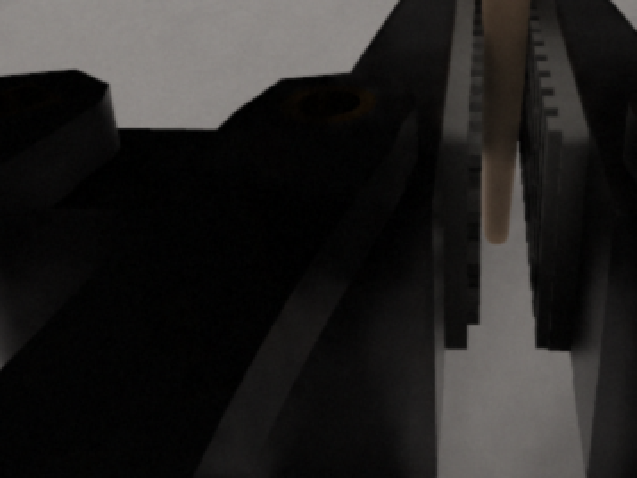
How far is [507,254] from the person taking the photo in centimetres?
16.3

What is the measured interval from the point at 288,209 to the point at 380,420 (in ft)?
0.074

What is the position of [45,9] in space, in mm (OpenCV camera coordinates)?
(-88, -77, 263)

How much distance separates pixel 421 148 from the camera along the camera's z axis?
5.1 cm

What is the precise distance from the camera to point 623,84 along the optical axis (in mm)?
58

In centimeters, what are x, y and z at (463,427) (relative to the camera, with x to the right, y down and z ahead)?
(2.8, 3.5, 14.4)

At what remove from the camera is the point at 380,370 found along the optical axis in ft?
0.169

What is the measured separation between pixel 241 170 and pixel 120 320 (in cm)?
1.2

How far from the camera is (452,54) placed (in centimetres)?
6.9

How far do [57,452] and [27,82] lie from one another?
3.4 centimetres

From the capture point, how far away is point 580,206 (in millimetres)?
56

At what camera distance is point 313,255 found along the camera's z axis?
0.034 meters

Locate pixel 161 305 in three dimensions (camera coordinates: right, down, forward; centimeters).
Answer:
(-0.6, 0.2, 3.2)

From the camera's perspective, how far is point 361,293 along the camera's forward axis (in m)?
0.048

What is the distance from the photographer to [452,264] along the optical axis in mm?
62
